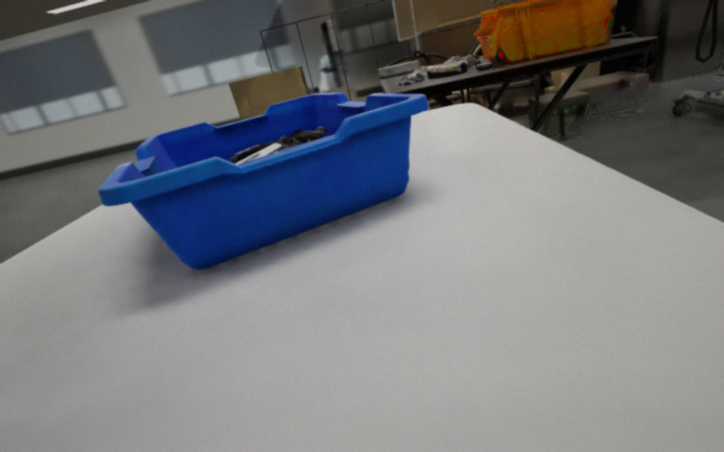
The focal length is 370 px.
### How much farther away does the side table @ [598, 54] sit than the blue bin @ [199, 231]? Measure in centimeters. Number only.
75.6

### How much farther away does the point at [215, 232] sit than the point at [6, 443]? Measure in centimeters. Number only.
9.7

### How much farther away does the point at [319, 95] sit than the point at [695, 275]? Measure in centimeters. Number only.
34.5

